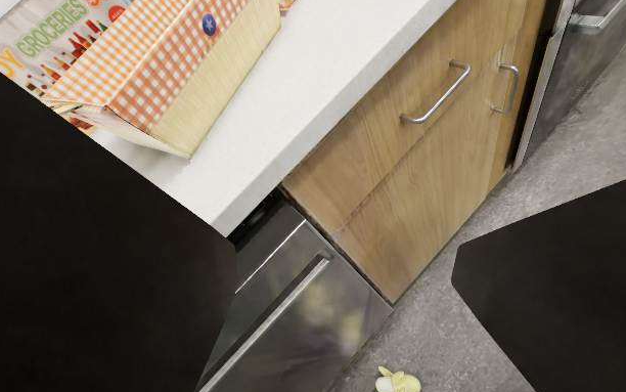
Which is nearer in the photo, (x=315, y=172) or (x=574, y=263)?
(x=574, y=263)

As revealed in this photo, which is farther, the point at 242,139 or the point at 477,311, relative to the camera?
the point at 242,139

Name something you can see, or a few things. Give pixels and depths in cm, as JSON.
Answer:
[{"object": "toy banana", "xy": [395, 388], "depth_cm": 80.7}]

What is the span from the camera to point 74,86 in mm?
331

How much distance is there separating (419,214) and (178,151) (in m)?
0.500

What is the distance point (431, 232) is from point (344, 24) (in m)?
0.574

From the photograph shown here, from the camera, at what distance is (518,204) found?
3.179 ft

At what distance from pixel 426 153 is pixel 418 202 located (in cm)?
12.8

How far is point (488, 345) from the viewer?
815 millimetres

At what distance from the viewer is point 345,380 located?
91.1 centimetres

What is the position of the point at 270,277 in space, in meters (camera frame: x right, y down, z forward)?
(-0.047, 0.090, 0.307)

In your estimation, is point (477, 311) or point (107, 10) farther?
point (107, 10)

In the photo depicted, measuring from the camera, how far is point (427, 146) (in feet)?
1.553

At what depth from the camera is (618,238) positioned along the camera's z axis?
0.035 meters

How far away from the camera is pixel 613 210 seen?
0.118 feet

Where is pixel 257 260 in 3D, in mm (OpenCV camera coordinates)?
(-58, 67, 290)

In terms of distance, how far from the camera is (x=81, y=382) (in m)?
0.025

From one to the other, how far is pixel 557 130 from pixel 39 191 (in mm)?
1384
